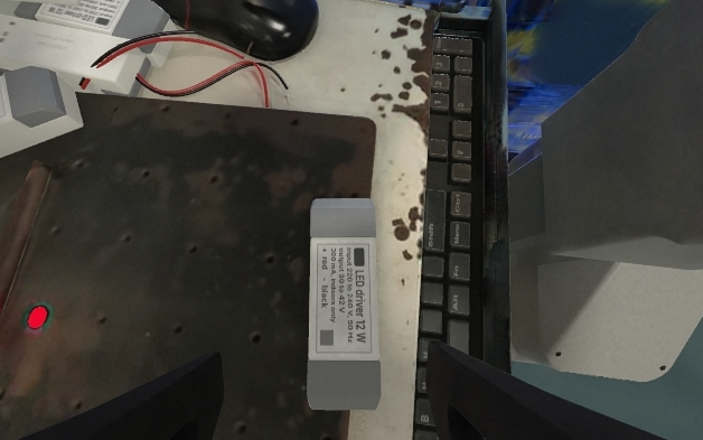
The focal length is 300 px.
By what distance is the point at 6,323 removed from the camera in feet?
0.465

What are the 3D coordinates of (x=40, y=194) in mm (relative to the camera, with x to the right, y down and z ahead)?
(-174, -14, 155)

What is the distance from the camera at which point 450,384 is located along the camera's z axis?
63 mm

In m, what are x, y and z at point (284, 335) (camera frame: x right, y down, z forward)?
(-0.034, 0.058, 0.147)

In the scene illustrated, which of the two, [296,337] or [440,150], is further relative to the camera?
[440,150]

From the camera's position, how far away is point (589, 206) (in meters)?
0.286

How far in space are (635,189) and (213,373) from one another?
1.022 ft

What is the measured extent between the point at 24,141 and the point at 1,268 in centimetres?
7.1

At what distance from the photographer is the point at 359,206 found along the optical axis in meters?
0.141

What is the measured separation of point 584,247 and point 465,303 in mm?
165

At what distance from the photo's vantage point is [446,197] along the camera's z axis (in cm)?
23.7

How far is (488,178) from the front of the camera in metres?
0.249

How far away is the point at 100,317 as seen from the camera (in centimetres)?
14.4

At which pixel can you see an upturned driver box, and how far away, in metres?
[27,41], 0.164 metres

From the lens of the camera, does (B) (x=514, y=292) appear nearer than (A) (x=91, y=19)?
No

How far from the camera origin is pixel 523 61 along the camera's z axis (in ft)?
1.677

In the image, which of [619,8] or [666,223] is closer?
[666,223]

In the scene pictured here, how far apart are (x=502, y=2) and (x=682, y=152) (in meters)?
0.188
